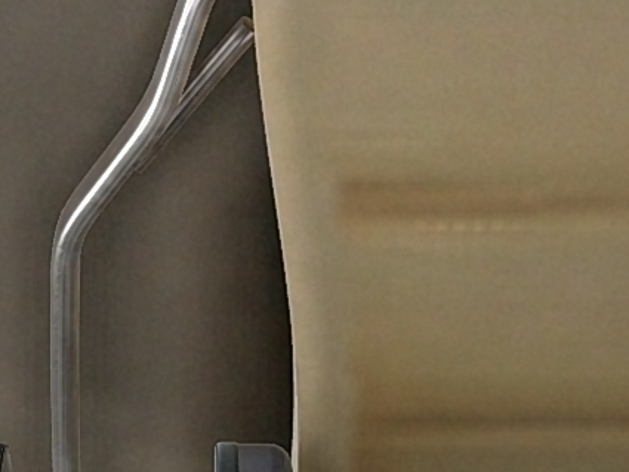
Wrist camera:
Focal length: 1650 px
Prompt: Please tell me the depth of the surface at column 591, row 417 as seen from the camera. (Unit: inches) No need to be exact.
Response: 6 inches.

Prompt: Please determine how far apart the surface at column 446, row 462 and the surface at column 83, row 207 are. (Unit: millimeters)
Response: 42 millimeters.

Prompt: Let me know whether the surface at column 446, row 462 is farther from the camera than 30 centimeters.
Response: Nope.

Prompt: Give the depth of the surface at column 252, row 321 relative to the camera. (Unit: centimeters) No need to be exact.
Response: 16 centimeters.

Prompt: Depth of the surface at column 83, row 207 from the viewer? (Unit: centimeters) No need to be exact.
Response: 14 centimeters.

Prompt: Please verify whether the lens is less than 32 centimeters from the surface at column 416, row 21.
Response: Yep.

